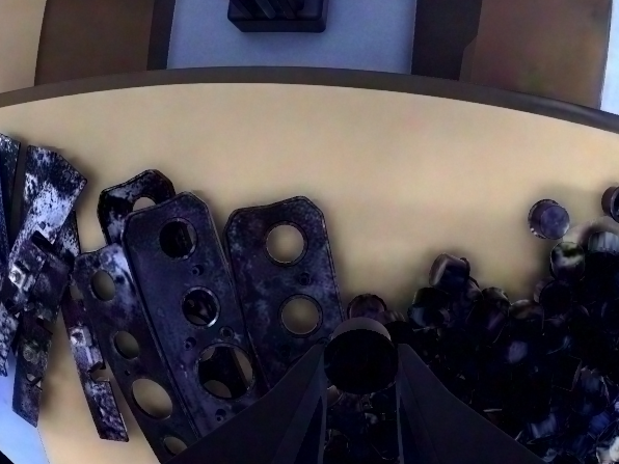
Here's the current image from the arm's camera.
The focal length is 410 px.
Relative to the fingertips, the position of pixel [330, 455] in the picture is lower.
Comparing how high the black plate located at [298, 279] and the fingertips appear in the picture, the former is higher.
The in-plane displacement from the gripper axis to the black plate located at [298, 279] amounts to 3.1 cm left and 2.2 cm down.
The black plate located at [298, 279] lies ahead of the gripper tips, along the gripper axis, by 8.3 cm.
